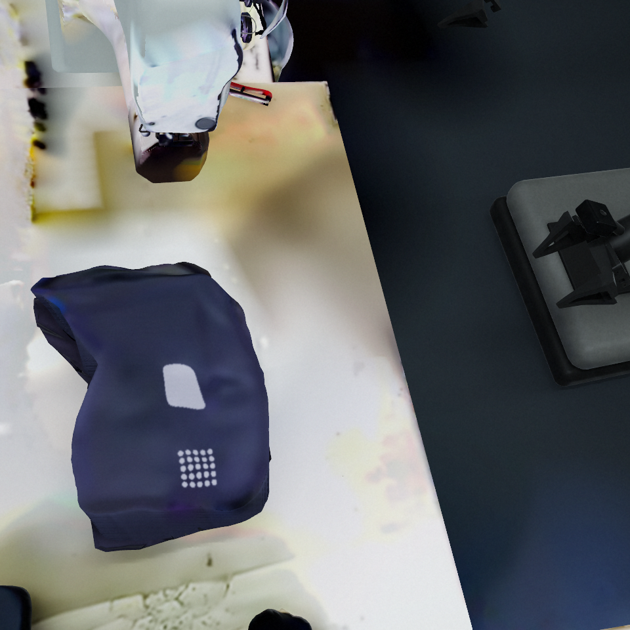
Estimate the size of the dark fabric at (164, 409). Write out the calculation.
Actual span ≈ 25.7 cm
Opposite edges: (131, 269), (193, 533)
Span in the image = sqrt((193 - 131)^2 + (533 - 269)^2) = 271 px
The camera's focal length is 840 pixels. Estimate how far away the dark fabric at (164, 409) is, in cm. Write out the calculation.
Depth = focal length * actual span / span in the image = 840 * 25.7 / 271 = 79.7 cm
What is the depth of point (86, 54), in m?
1.045
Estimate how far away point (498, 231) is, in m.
2.021
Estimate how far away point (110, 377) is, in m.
0.784
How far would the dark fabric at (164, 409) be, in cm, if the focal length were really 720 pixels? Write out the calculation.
Depth = focal length * actual span / span in the image = 720 * 25.7 / 271 = 68.3 cm
